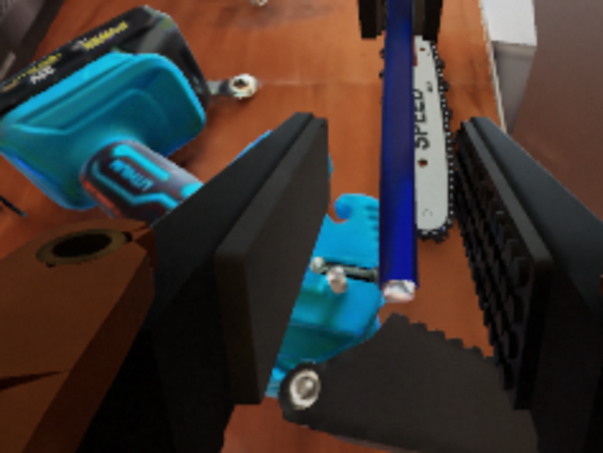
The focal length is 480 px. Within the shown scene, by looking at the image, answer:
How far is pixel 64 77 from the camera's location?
11.24 inches

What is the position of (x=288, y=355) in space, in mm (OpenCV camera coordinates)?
(-2, 42, 167)

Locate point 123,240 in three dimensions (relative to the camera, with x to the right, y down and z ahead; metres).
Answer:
(-0.013, 0.001, 0.043)

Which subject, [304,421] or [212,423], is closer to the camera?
[212,423]

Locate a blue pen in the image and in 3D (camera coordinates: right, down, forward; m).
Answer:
[390,281], at (0.020, 0.012, 0.105)

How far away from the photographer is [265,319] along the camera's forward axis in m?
0.060

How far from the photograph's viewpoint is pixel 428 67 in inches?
13.39

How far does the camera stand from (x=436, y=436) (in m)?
0.132

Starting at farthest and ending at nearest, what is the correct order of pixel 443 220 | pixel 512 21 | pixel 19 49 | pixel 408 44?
pixel 512 21 → pixel 19 49 → pixel 443 220 → pixel 408 44

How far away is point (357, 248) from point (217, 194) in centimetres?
12.8

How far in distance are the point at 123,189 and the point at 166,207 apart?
2.7cm

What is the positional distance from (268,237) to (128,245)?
0.020 meters

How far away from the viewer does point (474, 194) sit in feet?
0.256

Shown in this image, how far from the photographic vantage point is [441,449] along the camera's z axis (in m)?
0.130

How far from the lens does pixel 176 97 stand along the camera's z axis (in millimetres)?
296

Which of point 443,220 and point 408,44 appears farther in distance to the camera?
point 443,220

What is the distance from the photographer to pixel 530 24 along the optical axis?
0.999 metres
